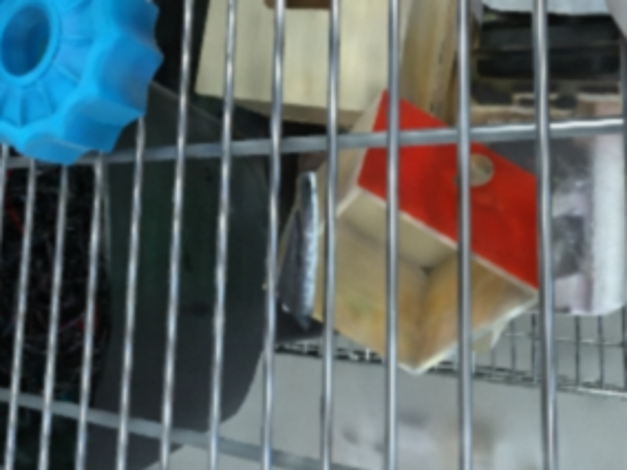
pixel <599, 137> range from camera: 574 millimetres
pixel <45, 318> range from camera: 489 millimetres
pixel <365, 210> range from camera: 464 millimetres
pixel <228, 362> range from camera: 524 millimetres
